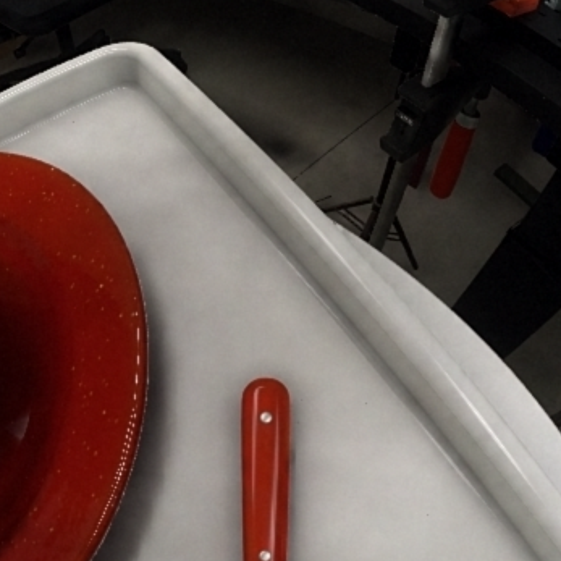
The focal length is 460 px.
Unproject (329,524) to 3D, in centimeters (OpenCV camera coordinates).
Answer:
(1.9, 8.9, 15.1)

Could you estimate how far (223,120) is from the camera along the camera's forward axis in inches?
8.73

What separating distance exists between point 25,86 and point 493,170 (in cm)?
138.8

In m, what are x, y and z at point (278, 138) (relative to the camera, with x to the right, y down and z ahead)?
(-0.003, -0.423, 1.318)

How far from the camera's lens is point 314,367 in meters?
0.183

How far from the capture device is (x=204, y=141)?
23.1 cm

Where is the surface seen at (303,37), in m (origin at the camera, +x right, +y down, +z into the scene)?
(0.099, -0.971, 1.659)

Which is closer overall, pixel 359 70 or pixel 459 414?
pixel 459 414

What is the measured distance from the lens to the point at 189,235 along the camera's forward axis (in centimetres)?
21.4

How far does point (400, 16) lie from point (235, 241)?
167 millimetres

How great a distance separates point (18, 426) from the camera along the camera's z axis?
0.519 ft

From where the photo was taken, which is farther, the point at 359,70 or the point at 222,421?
the point at 359,70

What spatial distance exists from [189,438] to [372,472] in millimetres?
71

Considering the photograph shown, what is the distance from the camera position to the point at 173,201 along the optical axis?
8.84 inches

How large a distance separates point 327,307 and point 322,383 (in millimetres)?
35

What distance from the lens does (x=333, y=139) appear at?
1.330m

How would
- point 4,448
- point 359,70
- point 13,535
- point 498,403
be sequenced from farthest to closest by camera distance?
point 359,70 > point 498,403 > point 4,448 > point 13,535

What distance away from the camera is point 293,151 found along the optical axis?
1292mm

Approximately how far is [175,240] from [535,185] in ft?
4.708

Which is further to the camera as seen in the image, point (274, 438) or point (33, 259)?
point (33, 259)

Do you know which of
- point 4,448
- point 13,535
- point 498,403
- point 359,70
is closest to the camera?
point 13,535

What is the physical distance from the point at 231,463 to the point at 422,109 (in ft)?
0.652

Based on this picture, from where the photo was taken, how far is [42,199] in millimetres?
198
